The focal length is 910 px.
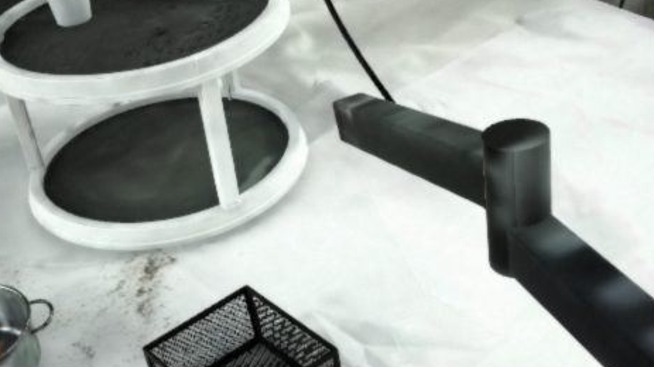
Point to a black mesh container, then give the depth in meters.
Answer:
[150,356], 0.662 meters

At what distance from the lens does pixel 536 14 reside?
1237 mm

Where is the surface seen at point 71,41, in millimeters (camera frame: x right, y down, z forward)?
(-250, -139, 884)

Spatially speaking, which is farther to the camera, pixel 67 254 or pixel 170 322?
pixel 67 254

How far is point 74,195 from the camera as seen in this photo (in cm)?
94.4

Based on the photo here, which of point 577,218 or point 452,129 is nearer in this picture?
point 452,129

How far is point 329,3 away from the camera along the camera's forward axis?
536mm

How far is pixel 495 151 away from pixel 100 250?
1.993 ft

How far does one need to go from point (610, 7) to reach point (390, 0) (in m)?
0.302

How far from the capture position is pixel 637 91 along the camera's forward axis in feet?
3.397

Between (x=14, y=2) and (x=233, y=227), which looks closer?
(x=233, y=227)

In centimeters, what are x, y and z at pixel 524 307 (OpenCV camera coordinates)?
(16.2, 10.1, 75.3)

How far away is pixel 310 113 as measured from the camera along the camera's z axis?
3.521 ft

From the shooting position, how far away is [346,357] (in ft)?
2.371

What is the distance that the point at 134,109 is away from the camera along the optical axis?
1.095m

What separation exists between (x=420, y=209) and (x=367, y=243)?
0.071 metres

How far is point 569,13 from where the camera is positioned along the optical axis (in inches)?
48.41

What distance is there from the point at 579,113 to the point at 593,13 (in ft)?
0.887
